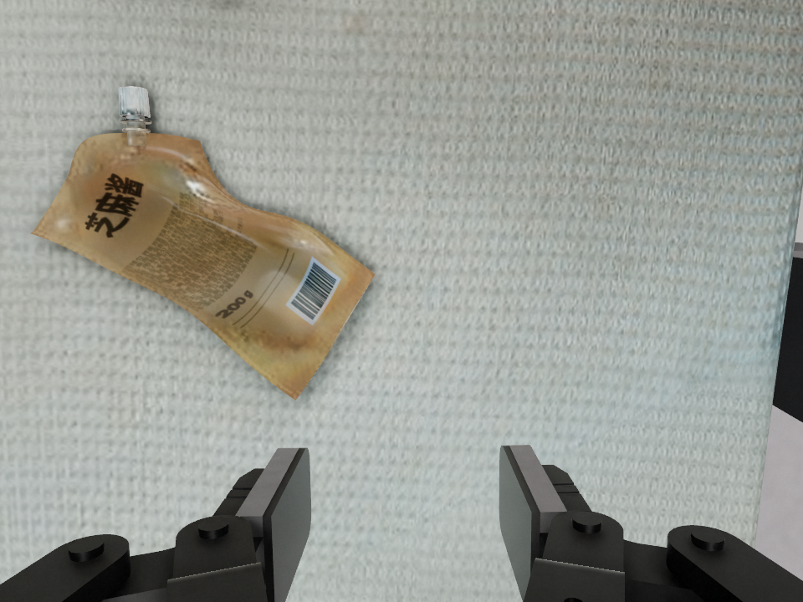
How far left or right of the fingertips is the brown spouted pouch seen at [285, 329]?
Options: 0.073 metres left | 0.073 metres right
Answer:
0.073 metres left
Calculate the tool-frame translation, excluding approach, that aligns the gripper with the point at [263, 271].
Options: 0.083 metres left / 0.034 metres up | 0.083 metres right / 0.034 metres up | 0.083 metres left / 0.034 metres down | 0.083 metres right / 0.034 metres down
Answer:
0.083 metres left / 0.034 metres up
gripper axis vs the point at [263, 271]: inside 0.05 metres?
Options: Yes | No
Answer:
No
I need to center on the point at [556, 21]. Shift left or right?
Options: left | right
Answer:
right
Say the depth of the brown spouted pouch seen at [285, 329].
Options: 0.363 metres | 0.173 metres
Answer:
0.363 metres
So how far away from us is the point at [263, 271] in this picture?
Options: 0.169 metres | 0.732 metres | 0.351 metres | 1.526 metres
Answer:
0.351 metres
